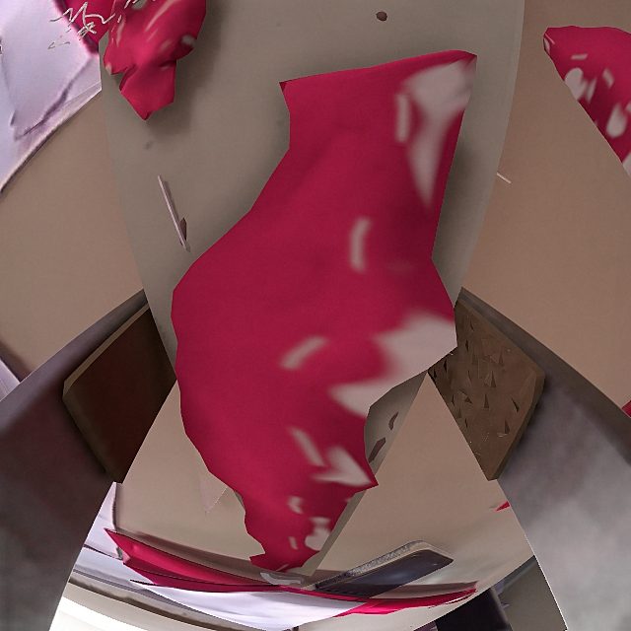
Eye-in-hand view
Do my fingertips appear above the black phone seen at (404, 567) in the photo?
yes

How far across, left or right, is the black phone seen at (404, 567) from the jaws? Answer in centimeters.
right by 8.4cm

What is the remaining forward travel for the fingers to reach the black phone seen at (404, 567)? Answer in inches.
approx. 1.1in

